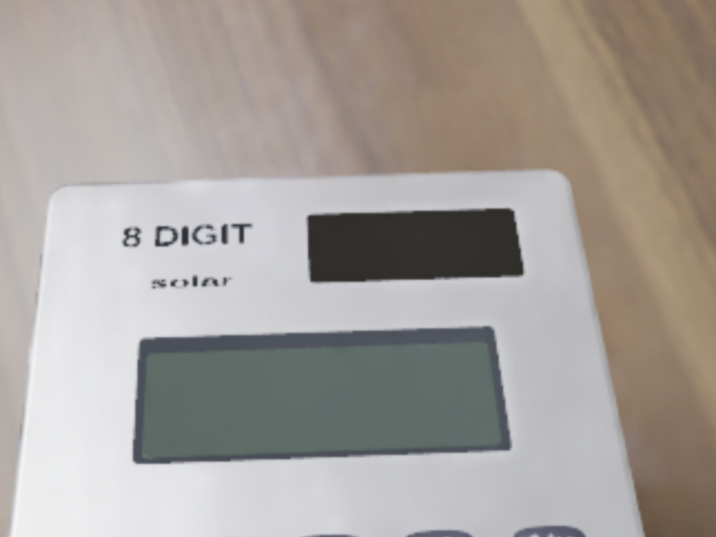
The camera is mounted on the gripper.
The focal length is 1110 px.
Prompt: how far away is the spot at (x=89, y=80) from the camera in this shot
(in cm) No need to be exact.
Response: The depth is 22 cm.

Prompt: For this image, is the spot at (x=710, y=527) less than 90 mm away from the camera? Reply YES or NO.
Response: NO.

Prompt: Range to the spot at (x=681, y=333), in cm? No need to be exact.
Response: I'd say 19 cm.

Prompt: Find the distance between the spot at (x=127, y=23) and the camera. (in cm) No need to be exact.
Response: Estimated at 22 cm.

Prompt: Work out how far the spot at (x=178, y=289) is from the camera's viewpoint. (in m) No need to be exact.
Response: Estimated at 0.11 m.

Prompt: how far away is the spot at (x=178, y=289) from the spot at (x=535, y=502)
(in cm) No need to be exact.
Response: The distance is about 4 cm.

